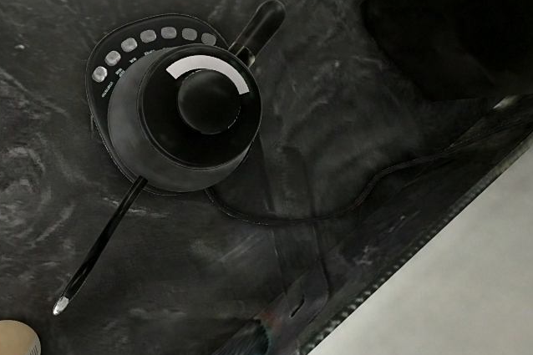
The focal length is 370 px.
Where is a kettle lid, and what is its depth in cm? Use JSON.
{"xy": [194, 97], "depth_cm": 20.3}
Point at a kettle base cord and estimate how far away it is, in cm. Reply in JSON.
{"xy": [317, 219], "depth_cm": 46.7}
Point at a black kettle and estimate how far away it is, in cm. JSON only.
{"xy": [184, 177], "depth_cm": 28.2}
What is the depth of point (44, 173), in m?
0.389
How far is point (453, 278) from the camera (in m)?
0.340
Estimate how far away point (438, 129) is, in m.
0.516
